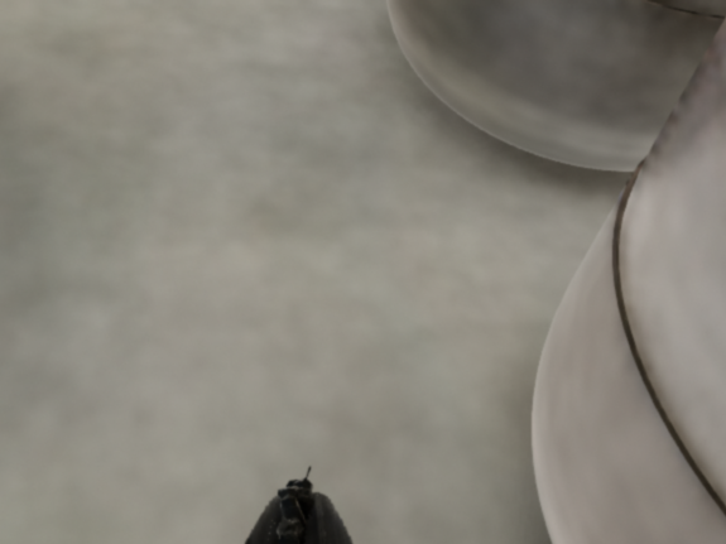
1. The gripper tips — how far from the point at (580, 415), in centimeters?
5.6cm.
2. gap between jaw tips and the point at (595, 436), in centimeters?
5.4cm.
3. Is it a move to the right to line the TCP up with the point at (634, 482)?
Yep.
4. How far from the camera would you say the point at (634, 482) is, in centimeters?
11.9cm.
